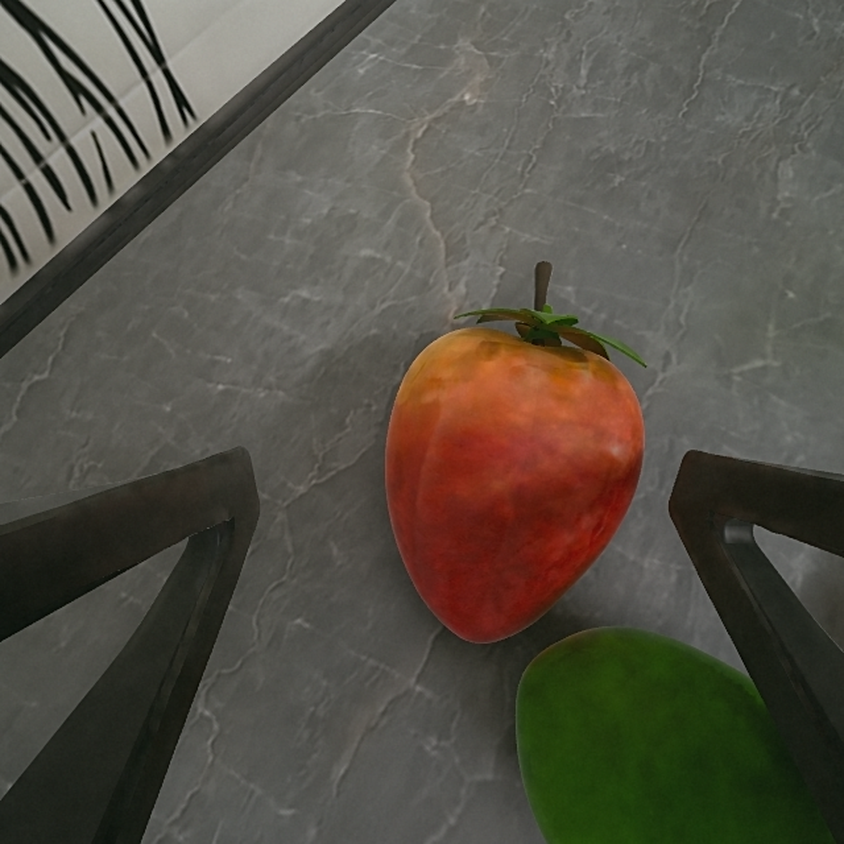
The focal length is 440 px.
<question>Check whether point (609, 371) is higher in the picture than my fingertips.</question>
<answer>yes</answer>
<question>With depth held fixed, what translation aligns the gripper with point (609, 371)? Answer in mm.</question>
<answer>right 30; up 22</answer>
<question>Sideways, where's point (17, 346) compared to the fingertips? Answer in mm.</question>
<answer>left 151</answer>
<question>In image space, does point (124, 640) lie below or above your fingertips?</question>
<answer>below</answer>
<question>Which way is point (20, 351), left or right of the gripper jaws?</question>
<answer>left</answer>
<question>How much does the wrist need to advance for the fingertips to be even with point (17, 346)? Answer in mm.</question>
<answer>73</answer>
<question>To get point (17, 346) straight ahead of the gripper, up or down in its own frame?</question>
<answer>up</answer>
